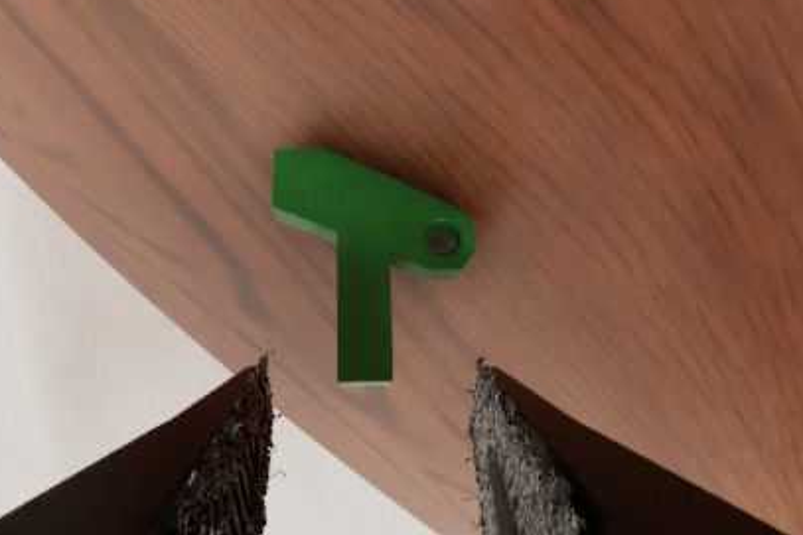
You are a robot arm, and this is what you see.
Question: hmm, point x=476, y=210... left of my hand or right?
[A] right [B] left
Answer: A

Question: What lateral offset separates the green t-shaped block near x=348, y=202 from the gripper's fingertips?
Answer: left by 0.3 inches

Question: Along the direction of approach, how far does the green t-shaped block lie ahead of the tips?
[A] 3.8 inches [B] 1.2 inches [C] 0.6 inches [D] 2.1 inches
Answer: D

Question: In this image, how far are the gripper's fingertips from point x=340, y=158?
[A] 4.6 inches [B] 2.8 inches [C] 1.7 inches
Answer: B

Question: how far is point x=476, y=210 in front of gripper along the direction its pointing
[A] 2.2 inches [B] 1.2 inches
Answer: A

